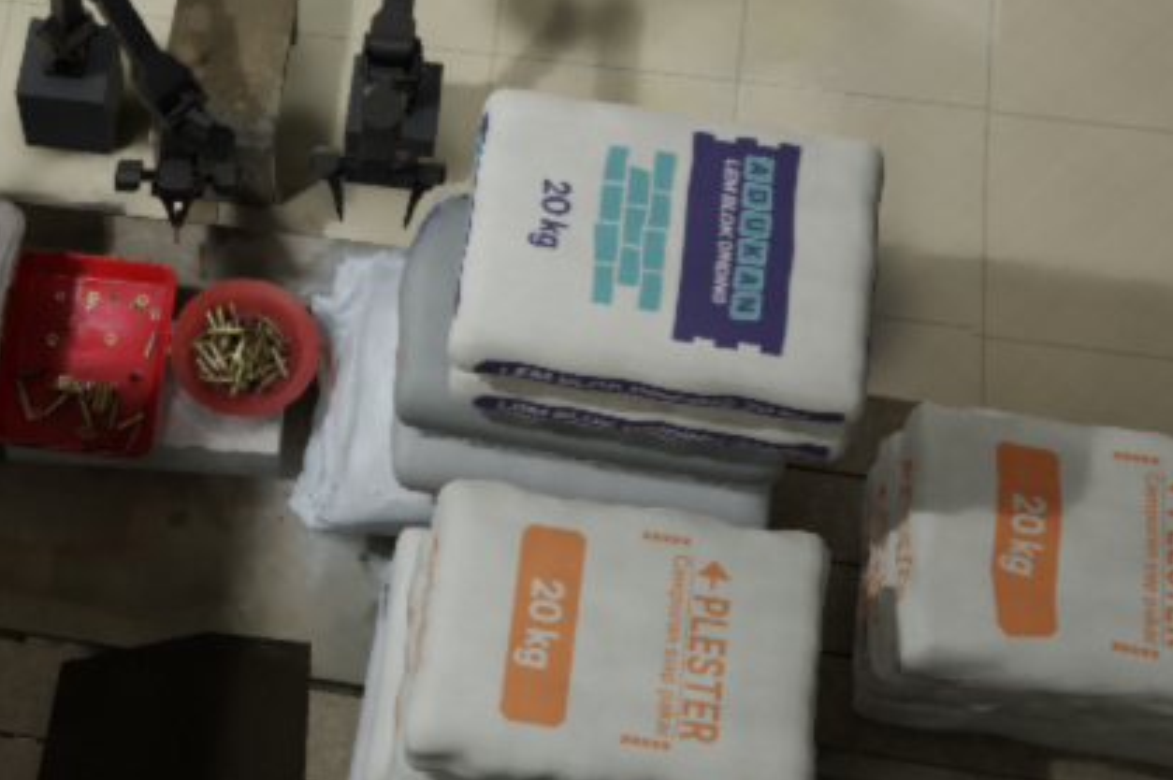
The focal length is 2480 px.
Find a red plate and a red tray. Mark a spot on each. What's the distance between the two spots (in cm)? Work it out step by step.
Red plate: pixel (287, 312), depth: about 366.7 cm
Red tray: pixel (71, 270), depth: about 372.0 cm
Offset across the image: about 33.0 cm
Depth offset = 372.0 - 366.7 = 5.3 cm
Distance = sqrt(offset across the image^2 + depth offset^2) = sqrt(33.0^2 + 5.3^2) = 33.4 cm
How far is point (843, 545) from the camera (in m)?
3.625
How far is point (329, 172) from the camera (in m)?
3.419
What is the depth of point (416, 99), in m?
3.863
